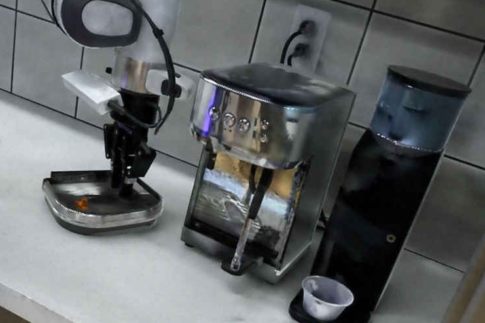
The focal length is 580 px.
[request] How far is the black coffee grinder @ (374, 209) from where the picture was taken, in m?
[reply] 0.846 metres.
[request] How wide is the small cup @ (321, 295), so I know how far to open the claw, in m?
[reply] 0.071 metres.
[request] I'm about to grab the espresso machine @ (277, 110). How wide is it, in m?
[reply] 0.222 metres.
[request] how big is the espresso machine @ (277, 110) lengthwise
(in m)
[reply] 0.325 metres.
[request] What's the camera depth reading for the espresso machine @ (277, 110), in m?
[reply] 0.706 metres.
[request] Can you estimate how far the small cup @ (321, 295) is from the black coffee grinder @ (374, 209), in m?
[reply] 0.149 metres.
